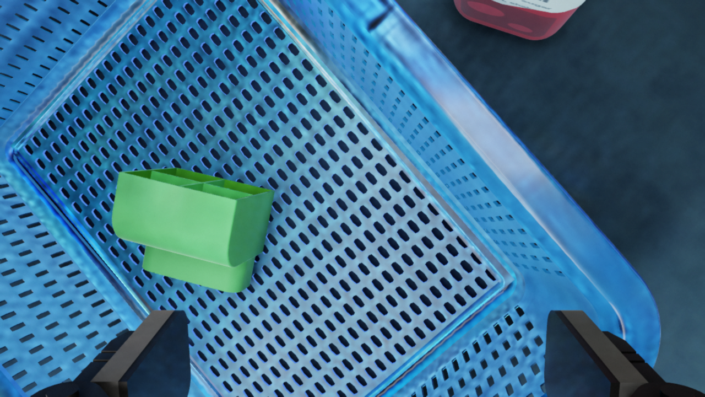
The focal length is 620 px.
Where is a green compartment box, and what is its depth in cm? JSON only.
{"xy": [161, 204], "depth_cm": 30.4}
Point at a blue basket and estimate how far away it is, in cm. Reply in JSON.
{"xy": [493, 158], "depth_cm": 23.9}
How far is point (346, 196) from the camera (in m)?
0.352
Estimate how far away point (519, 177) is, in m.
0.238
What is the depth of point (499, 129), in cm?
23.8
